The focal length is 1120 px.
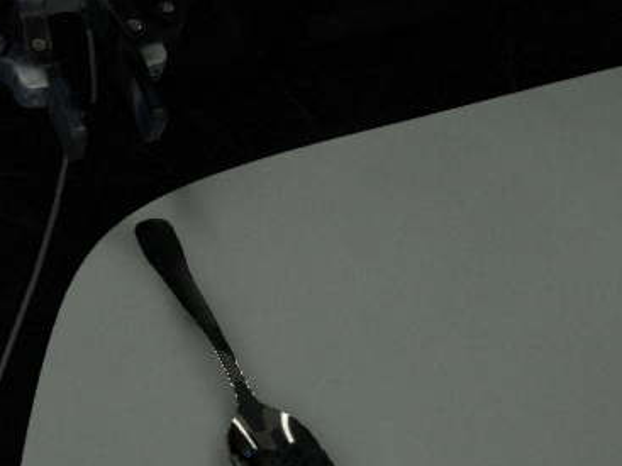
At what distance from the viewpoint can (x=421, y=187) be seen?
0.565 metres

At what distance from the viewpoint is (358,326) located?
1.620 feet

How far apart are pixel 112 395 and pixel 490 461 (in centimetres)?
15.3

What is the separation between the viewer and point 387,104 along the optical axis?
1.849 meters

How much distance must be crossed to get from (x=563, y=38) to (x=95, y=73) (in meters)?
0.864

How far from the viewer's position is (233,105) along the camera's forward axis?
1794mm

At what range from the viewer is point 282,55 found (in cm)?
177.9

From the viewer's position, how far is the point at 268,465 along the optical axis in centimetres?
43.3

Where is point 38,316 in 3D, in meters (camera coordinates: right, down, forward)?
(-0.352, 0.107, 1.434)

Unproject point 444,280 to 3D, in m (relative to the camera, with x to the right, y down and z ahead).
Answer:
(0.061, 0.022, 0.521)

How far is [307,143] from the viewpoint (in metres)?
1.752

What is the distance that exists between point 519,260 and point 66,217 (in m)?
1.121

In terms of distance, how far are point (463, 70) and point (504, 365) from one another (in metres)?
1.504

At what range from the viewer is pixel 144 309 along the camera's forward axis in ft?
1.588

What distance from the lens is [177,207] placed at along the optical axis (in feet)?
1.744

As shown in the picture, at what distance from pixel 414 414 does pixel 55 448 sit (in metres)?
0.145

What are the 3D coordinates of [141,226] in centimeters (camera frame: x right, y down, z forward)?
(-7.8, -0.3, 51.4)
